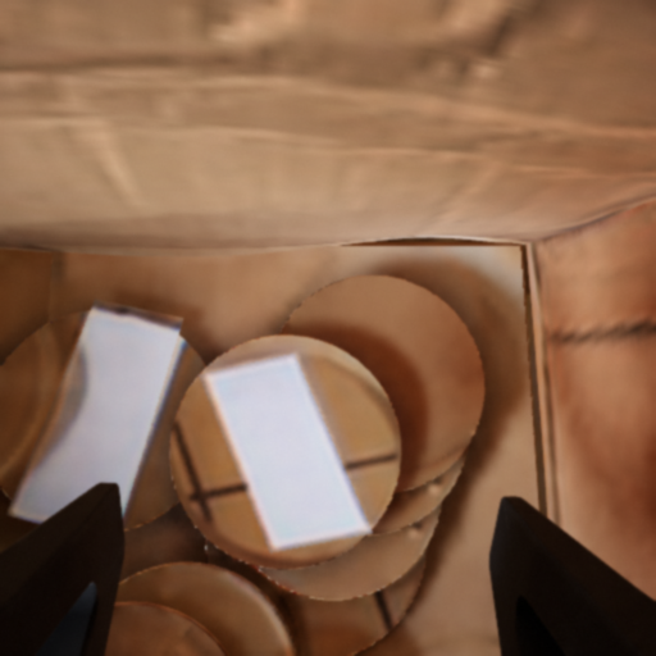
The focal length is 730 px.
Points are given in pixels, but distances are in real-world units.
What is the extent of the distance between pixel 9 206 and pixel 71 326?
41 millimetres

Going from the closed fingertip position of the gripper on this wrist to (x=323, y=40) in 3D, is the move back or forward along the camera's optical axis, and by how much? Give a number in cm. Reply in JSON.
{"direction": "back", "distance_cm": 3.0}

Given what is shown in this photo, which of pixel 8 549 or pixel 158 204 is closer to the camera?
pixel 8 549

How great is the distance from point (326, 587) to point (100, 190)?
9.5 cm

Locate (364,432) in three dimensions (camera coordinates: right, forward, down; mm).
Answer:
(8, 158, 23)

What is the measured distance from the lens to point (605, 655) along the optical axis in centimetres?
7.5

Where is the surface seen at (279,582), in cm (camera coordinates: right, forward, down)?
(-1.0, 15.8, 5.5)

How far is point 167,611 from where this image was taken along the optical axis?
15.1 cm

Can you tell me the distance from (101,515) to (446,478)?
0.087m

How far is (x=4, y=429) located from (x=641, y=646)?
132 millimetres

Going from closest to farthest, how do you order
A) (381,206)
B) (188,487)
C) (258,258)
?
1. (381,206)
2. (188,487)
3. (258,258)

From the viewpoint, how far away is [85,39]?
0.274ft

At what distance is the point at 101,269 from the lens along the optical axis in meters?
0.173

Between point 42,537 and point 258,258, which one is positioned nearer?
point 42,537

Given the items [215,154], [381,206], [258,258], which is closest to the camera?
[215,154]

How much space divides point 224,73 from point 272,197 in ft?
0.126

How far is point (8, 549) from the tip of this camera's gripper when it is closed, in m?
0.046

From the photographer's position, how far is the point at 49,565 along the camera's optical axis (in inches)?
3.24

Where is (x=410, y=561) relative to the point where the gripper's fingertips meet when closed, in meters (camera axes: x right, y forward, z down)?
(0.021, 0.048, 0.022)

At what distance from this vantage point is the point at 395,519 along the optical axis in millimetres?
162

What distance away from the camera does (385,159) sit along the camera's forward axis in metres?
0.108

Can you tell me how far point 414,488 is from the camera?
16.4 centimetres

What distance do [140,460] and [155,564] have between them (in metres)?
0.023

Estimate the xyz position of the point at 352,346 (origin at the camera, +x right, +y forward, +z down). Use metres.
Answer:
(0.006, 0.166, 0.004)

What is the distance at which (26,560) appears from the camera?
8.2 cm

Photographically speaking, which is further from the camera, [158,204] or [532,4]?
[158,204]

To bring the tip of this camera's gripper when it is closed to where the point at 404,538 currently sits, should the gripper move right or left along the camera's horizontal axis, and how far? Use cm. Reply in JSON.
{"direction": "right", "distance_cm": 2.0}
